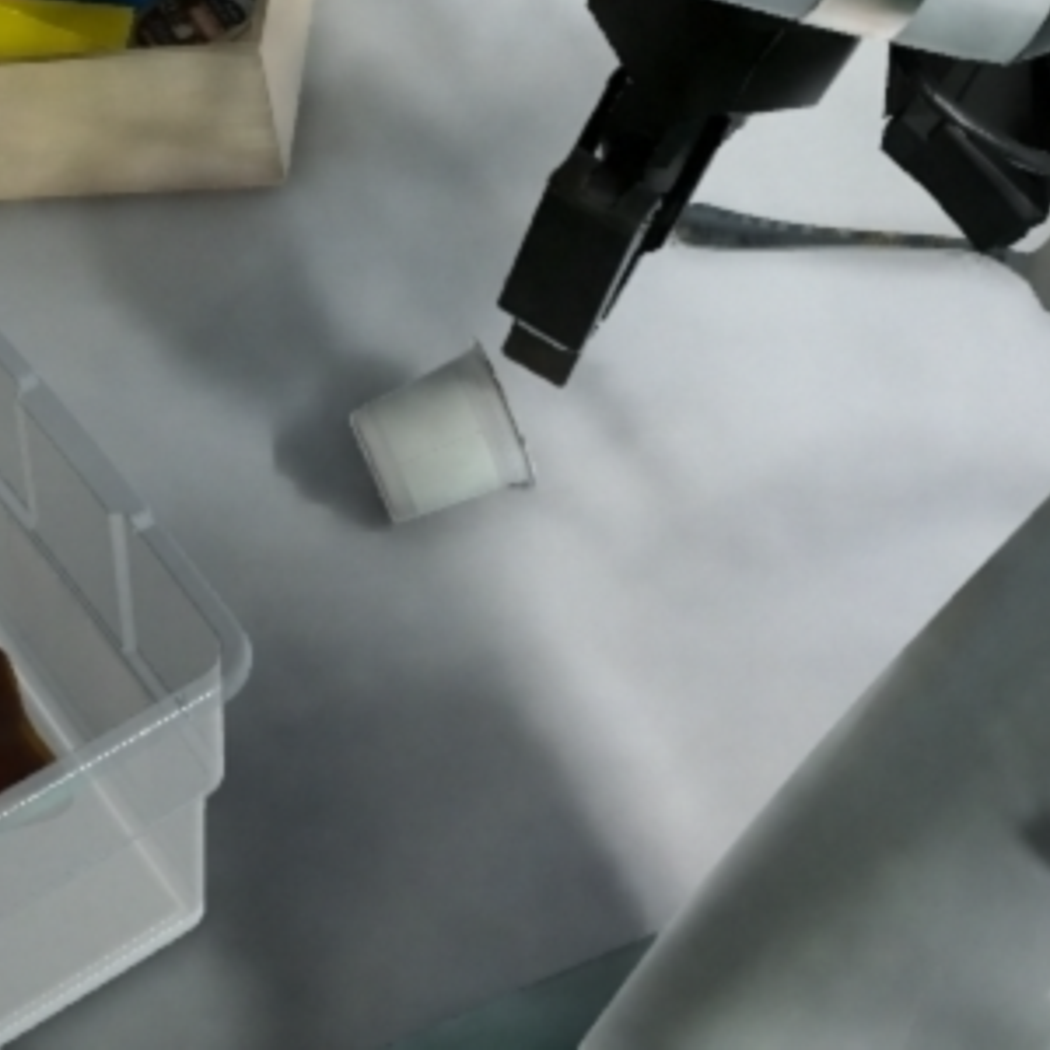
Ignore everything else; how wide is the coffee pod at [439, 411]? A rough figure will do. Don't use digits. Five centimetres
